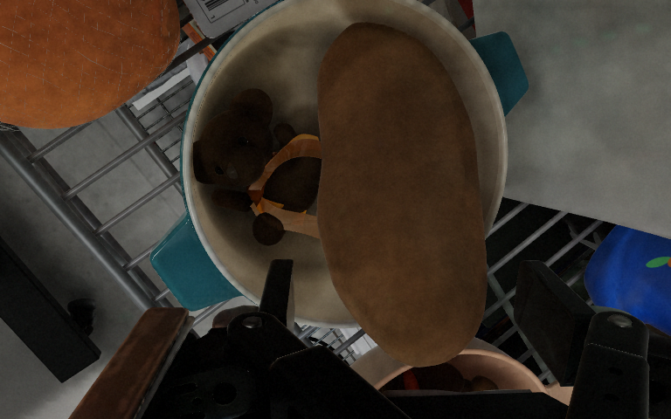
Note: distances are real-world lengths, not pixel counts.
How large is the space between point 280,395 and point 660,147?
148 mm

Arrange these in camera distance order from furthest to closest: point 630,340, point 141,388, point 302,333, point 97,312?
1. point 97,312
2. point 302,333
3. point 630,340
4. point 141,388

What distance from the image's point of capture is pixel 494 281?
0.286 meters

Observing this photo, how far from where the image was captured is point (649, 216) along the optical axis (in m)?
0.185

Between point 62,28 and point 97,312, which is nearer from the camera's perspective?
point 62,28

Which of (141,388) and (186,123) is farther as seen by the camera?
(186,123)

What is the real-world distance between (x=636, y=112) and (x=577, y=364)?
0.302 ft

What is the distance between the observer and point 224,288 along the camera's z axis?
18.3cm

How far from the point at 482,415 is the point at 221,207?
163 millimetres

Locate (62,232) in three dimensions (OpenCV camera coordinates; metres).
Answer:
(-0.482, 0.041, 0.895)

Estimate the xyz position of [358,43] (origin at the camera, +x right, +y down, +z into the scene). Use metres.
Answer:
(0.009, -0.066, 0.202)

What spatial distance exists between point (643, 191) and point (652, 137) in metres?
0.023

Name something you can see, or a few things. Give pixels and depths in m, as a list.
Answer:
- small brown teddy bear (240,142): 0.202 m

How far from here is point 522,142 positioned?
0.237 metres

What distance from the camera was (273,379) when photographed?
0.323ft

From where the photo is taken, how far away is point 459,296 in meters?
0.163

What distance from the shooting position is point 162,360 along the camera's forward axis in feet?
0.318

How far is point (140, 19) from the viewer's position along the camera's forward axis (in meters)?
0.168
